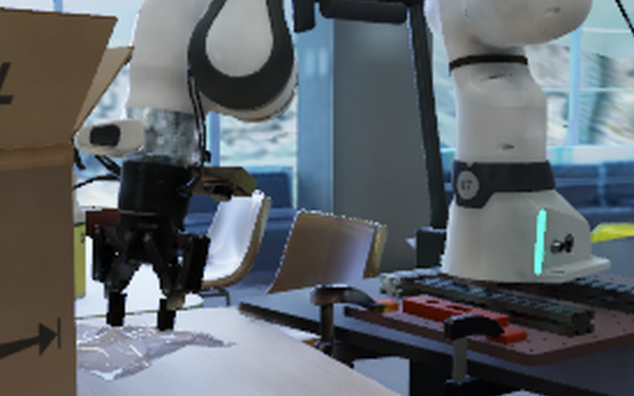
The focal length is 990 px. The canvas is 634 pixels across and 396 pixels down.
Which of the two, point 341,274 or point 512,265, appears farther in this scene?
point 341,274

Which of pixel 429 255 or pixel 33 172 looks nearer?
pixel 33 172

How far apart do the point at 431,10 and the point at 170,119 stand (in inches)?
17.40

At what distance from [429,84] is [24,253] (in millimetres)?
955

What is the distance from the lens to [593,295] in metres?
1.252

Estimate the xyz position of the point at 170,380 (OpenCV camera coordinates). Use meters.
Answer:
(-0.154, 0.192, 1.035)

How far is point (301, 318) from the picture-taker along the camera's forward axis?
4.045 ft

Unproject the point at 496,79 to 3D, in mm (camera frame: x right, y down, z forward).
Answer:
(214, -141, 1206)

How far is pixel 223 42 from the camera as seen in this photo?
904 millimetres

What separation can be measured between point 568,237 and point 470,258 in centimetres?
13.3

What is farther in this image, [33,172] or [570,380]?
[570,380]

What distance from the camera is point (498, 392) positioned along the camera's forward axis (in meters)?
1.052

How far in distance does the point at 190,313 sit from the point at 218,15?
55.5cm

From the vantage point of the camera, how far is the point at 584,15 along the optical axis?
113.2 centimetres

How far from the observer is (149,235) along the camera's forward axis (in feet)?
3.273

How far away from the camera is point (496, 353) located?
1.045 metres

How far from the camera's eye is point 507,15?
113.8cm
